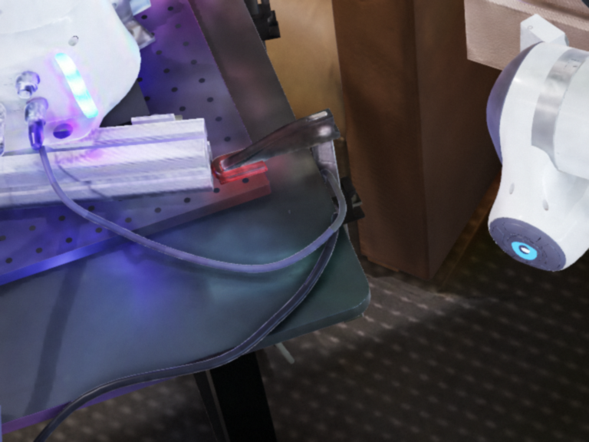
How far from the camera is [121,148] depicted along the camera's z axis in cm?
125.3

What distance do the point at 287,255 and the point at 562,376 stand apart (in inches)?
33.91

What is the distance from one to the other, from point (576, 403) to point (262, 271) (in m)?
0.874

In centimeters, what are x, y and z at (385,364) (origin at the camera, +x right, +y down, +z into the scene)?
(12.0, 19.0, 205.1)

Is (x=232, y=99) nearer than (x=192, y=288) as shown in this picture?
No

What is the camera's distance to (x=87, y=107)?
4.157ft

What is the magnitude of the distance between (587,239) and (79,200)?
41.6cm

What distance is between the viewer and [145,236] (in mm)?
1271

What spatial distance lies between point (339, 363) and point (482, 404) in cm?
20.0

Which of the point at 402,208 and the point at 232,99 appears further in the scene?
the point at 402,208

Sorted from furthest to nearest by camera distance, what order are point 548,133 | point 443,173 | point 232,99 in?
point 443,173 > point 232,99 > point 548,133

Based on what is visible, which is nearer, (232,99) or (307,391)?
(232,99)

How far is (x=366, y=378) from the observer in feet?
6.695

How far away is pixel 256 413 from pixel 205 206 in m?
0.501

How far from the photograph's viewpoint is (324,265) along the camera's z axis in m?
1.218

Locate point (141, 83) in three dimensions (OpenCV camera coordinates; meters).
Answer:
(-0.135, -0.121, 1.367)

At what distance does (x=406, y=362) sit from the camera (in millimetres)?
2049

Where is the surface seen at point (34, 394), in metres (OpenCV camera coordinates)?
(-0.199, 0.133, 1.184)

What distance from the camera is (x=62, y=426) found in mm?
2051

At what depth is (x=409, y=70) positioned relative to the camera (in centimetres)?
176.3

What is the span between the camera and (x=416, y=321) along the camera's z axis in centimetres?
208.9

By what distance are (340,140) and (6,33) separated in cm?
77.6

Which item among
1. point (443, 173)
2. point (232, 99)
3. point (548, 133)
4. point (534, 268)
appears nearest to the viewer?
point (548, 133)
